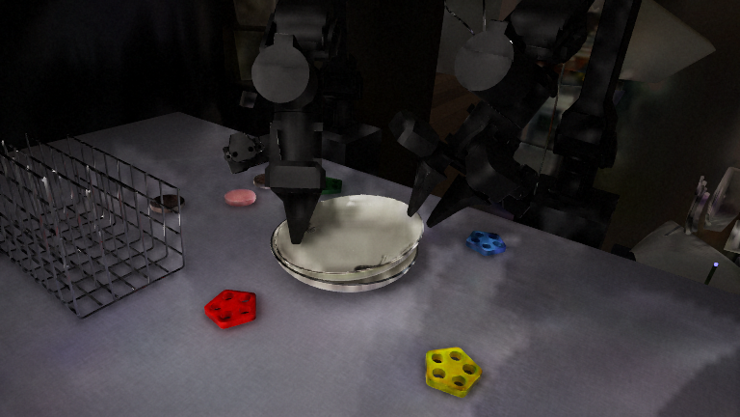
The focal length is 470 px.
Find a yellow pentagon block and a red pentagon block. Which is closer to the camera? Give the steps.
Yellow pentagon block: pixel (456, 374), depth ≈ 43.0 cm
Red pentagon block: pixel (239, 306), depth ≈ 49.0 cm
Depths: 43.0 < 49.0
Closer to the camera: yellow pentagon block
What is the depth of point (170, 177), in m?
0.765
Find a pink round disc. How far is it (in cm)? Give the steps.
Pixel: (242, 201)
Edge pixels: (224, 197), (255, 197)
Span in pixels = 255 − 224 = 31 px
Actual span ≈ 4.4 cm
Distance = focal length × actual span ÷ span in pixels = 470 × 4.4 ÷ 31 = 66.7 cm
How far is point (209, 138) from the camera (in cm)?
93.0
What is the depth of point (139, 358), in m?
0.430
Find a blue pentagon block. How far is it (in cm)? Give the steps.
Pixel: (488, 245)
Edge pixels: (466, 240), (505, 247)
Span in pixels = √((505 − 466)² + (247 − 240)²) = 40 px
Actual span ≈ 5.2 cm
Distance = focal length × actual span ÷ span in pixels = 470 × 5.2 ÷ 40 = 61.1 cm
